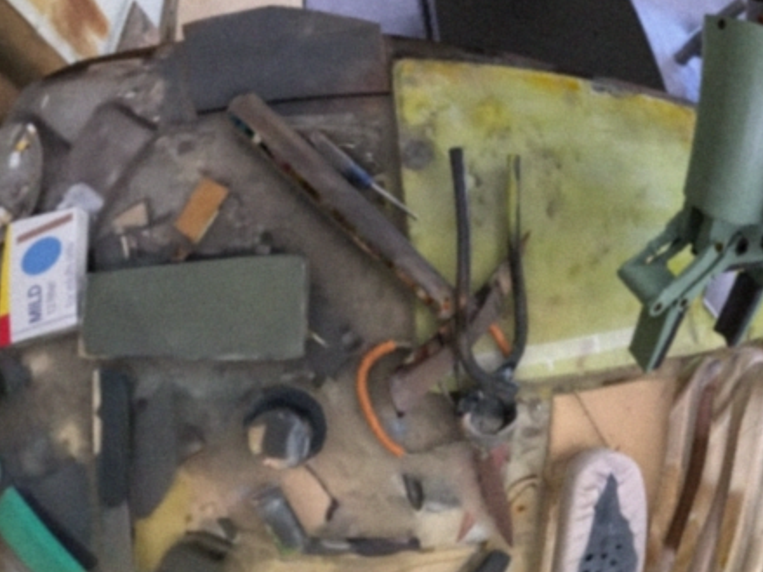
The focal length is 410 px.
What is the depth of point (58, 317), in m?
0.251
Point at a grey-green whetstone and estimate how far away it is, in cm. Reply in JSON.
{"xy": [221, 292], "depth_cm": 26.2}
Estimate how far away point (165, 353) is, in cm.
25.7
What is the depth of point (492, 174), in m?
0.292
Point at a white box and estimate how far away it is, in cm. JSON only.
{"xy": [44, 282], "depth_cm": 25.3}
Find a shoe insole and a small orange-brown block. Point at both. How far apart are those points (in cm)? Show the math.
Shoe insole: at (607, 525), depth ~ 22.8 cm
Small orange-brown block: at (204, 204), depth ~ 28.8 cm
Gap across the image ~ 38.7 cm
Depth gap = 28.8 - 22.8 = 6.0 cm
Distance = sqrt(gap across the image**2 + depth gap**2) = sqrt(38.7**2 + 6.0**2) = 39.2 cm
